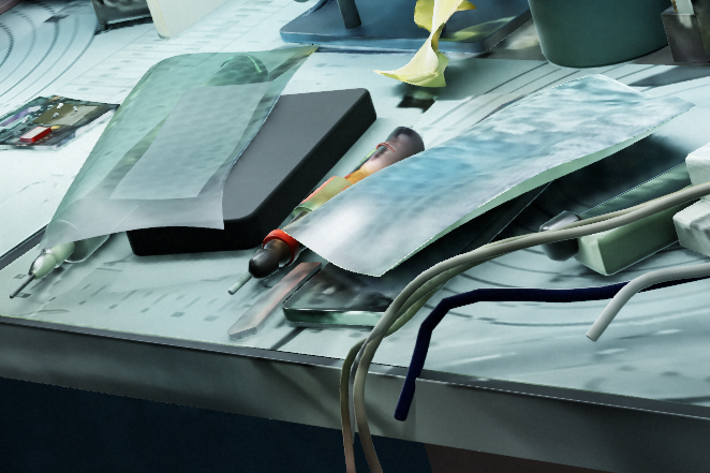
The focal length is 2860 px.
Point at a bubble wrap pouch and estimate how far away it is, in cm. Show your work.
Position in the image: (449, 171)
Endpoints: (319, 254), (634, 89)
Apparent span = √((634 − 319)² + (254 − 89)²) = 356 px
Real span ≈ 16.2 cm
Distance from the camera = focal length × real span ÷ apparent span = 2860 × 16.2 ÷ 356 = 130.1 cm
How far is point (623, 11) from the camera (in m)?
1.352
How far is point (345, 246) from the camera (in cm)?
120.3
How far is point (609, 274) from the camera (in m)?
1.155
